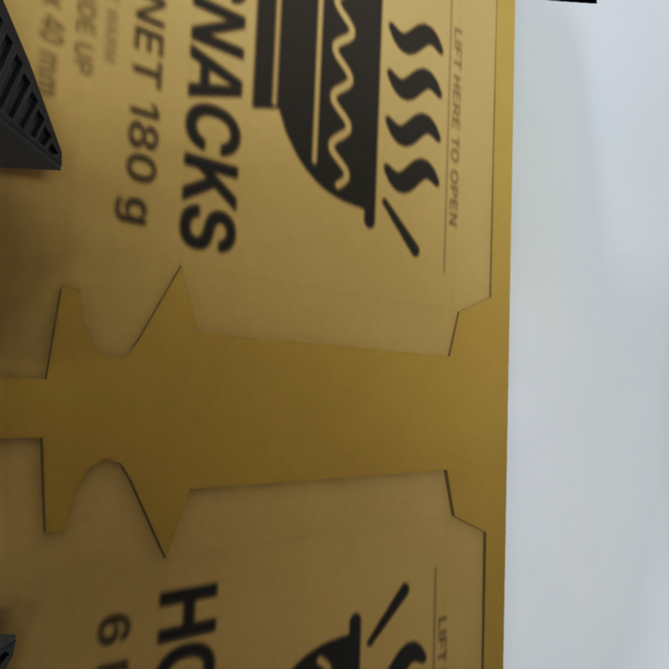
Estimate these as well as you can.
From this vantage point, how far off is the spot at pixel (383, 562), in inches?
roughly 11.0 in
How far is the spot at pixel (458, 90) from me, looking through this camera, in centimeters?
roughly 32.1 cm
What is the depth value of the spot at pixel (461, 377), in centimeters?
roughly 31.5 cm
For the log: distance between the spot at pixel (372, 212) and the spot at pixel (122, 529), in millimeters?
roughly 145 mm
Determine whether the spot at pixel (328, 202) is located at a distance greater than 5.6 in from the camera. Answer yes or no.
yes
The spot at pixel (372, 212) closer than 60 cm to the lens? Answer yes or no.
yes
